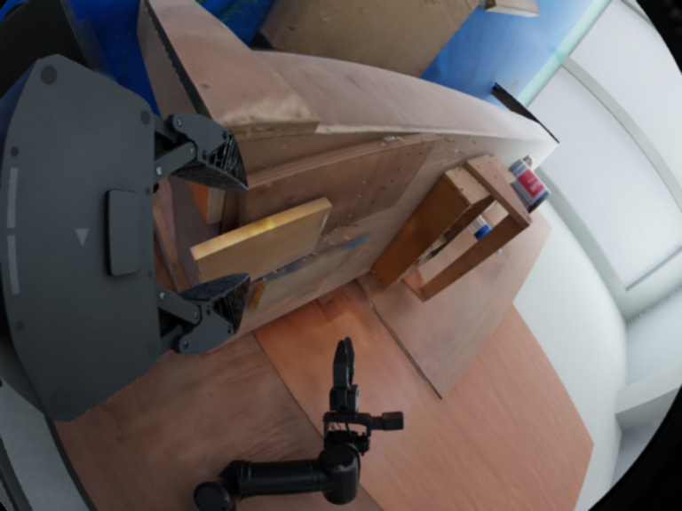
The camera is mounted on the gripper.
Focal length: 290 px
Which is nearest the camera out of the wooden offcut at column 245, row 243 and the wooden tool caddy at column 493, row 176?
the wooden offcut
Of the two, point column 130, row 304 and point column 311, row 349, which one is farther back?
point column 311, row 349
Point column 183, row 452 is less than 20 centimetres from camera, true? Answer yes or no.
no
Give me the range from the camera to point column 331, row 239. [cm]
approximately 52.4 centimetres
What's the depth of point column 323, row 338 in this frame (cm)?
approximately 83.9 centimetres
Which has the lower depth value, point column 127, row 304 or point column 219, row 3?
point column 127, row 304
